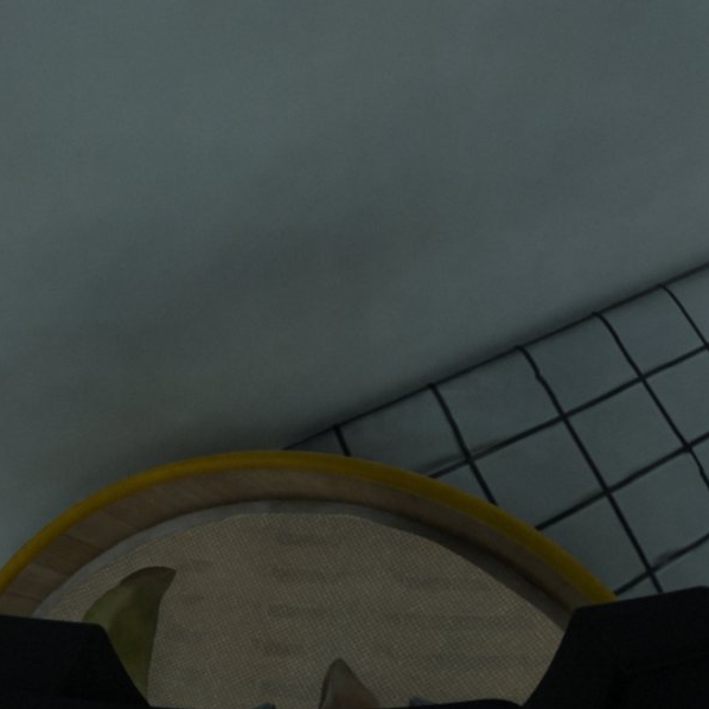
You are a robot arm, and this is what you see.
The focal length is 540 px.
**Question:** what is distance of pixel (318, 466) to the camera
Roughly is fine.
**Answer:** 15 cm.

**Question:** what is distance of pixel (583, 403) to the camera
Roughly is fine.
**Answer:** 23 cm.

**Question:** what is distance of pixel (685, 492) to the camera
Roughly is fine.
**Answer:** 20 cm.

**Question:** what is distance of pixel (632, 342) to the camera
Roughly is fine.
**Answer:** 24 cm.

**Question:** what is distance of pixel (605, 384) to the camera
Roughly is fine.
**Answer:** 23 cm.

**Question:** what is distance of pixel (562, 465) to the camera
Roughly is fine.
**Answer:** 21 cm.

